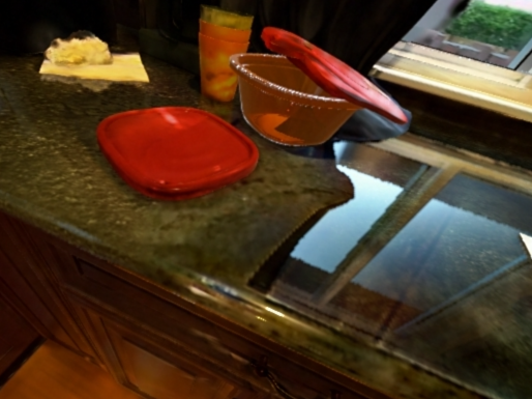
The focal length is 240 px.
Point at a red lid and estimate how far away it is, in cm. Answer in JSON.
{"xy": [196, 147], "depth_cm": 26.9}
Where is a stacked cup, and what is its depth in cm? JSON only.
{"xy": [230, 17], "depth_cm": 32.0}
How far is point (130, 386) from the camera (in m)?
0.70
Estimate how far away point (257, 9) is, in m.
0.50
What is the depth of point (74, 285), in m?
0.31
